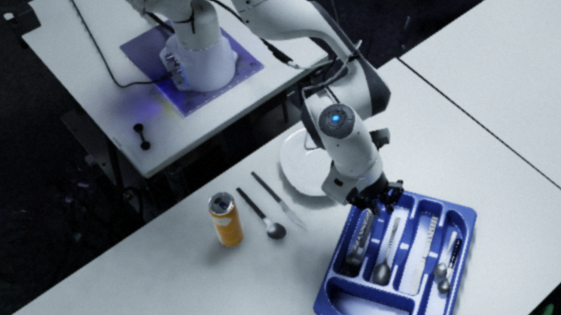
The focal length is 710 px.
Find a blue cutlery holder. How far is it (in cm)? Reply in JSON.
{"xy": [379, 303], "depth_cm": 152.9}
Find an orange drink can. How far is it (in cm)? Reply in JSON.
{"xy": [223, 203], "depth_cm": 151.8}
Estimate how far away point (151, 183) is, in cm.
215.8
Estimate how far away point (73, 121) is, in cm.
239.0
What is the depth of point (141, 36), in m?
1.988
